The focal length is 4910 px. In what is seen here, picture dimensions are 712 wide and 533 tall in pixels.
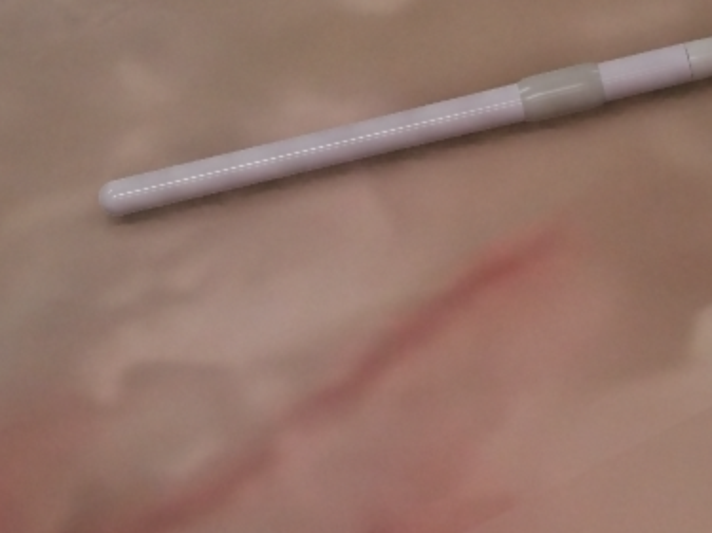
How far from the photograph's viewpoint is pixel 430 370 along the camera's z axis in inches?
33.67

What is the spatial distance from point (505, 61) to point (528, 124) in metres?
0.017

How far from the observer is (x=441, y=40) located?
909mm

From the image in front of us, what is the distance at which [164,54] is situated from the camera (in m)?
0.918

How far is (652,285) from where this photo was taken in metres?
0.860

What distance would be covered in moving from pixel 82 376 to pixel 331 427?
4.8 cm

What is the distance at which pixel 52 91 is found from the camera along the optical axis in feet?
3.005

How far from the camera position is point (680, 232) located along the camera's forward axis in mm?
868

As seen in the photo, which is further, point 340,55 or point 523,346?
point 340,55

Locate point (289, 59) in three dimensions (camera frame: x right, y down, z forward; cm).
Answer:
(-1.2, -3.8, 91.2)

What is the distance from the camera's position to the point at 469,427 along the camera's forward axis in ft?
2.772

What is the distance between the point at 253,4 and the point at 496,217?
7.6 centimetres

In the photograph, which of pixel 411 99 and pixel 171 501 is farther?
pixel 411 99

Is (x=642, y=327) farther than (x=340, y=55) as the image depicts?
No

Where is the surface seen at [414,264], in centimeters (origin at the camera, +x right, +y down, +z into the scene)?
(1.0, 0.0, 87.2)

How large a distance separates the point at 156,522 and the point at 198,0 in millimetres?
127

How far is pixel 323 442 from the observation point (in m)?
0.848
